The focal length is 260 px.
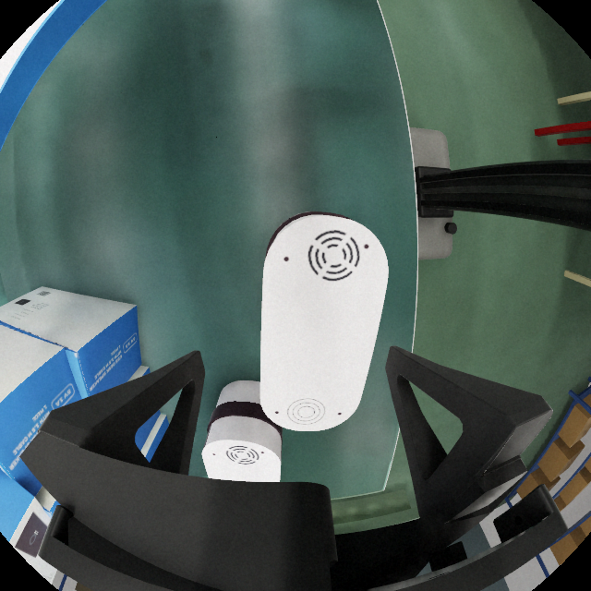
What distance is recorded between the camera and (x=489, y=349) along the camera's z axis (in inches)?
46.74

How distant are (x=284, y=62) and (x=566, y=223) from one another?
42.9 centimetres

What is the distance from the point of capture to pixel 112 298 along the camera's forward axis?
25.2 centimetres

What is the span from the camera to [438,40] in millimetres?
660

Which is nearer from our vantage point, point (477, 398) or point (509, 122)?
point (477, 398)

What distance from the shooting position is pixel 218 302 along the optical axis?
0.842 ft

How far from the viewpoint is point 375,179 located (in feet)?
0.726

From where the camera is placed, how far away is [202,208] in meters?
0.226

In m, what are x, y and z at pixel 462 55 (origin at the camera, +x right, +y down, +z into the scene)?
(0.800, -1.150, 0.679)

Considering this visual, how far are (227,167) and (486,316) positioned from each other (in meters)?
1.414

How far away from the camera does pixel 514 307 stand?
3.637 feet

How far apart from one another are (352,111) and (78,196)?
1.014 ft

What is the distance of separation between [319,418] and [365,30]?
0.381 metres

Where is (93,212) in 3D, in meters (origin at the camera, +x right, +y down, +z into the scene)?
(-0.224, -0.092, 0.219)

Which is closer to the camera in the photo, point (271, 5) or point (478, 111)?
point (271, 5)

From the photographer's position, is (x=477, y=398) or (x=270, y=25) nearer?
(x=477, y=398)

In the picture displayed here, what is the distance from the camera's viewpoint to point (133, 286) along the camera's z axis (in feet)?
0.814
